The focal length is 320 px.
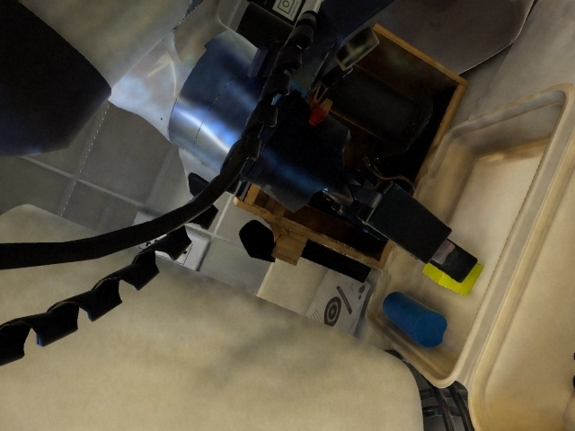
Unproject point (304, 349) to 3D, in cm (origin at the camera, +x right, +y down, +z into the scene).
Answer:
(1.0, 8.4, 19.8)

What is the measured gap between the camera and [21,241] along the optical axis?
0.169 m

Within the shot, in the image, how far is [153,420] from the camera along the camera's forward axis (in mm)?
144

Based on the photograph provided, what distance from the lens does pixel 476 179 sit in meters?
0.308

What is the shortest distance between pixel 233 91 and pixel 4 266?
147 mm

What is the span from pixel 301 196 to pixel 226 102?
0.244ft

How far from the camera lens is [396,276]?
1.099 feet

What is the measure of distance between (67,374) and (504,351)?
22.8cm

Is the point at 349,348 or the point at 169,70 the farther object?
the point at 349,348

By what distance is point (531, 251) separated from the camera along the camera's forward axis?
0.190 metres

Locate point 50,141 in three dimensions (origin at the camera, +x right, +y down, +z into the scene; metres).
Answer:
(-0.085, -0.026, 0.113)

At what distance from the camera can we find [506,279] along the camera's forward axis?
19.4 centimetres

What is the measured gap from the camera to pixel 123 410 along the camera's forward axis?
0.141 meters

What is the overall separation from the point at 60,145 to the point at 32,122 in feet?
0.066

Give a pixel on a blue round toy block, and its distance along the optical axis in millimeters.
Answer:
(416,317), 263 millimeters

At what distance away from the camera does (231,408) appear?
158 millimetres

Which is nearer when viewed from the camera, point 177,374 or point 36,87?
point 36,87

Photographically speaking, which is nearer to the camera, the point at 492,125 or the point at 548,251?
the point at 548,251
